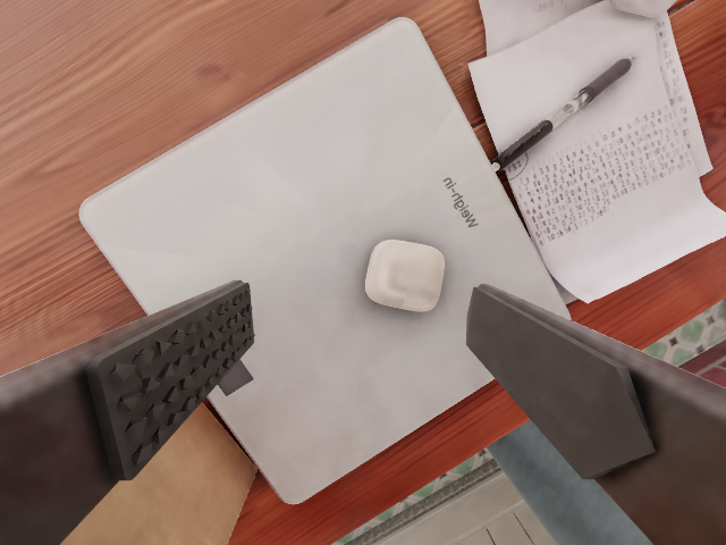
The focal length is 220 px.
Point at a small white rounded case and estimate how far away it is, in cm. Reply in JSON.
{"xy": [393, 285], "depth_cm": 13.7}
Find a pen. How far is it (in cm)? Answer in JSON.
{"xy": [599, 86], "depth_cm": 16.8}
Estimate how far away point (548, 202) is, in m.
0.184
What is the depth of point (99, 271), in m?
0.174
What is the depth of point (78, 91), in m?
0.163
